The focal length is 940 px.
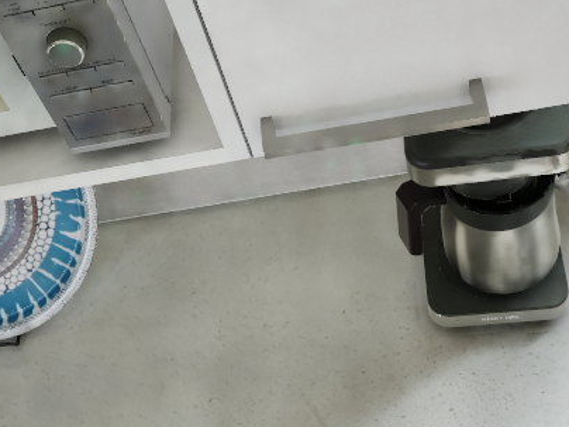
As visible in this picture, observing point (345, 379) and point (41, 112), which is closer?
point (41, 112)

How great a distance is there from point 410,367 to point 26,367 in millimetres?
535

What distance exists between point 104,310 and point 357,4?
0.801m

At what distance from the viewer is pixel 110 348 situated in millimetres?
1302

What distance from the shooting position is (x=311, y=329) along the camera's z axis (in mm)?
1256

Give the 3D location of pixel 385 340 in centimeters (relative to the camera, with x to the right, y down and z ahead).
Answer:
(12.9, 16.3, 122.5)

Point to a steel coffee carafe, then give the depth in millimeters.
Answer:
(497,238), 1084 millimeters

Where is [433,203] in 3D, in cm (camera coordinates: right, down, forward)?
(17.1, -1.1, 110.2)

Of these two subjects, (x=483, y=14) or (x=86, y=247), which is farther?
(x=86, y=247)

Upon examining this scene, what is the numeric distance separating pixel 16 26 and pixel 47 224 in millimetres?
637

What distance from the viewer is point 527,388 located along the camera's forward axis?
1149 millimetres

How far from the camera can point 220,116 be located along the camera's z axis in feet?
2.441

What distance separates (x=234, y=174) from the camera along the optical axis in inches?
53.68

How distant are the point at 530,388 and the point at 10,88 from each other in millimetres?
716

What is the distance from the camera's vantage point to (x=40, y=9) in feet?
2.171

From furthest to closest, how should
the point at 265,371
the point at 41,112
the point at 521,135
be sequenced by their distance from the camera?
the point at 265,371
the point at 521,135
the point at 41,112

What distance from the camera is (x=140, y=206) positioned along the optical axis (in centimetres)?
141.5

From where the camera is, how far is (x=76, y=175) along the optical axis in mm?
796
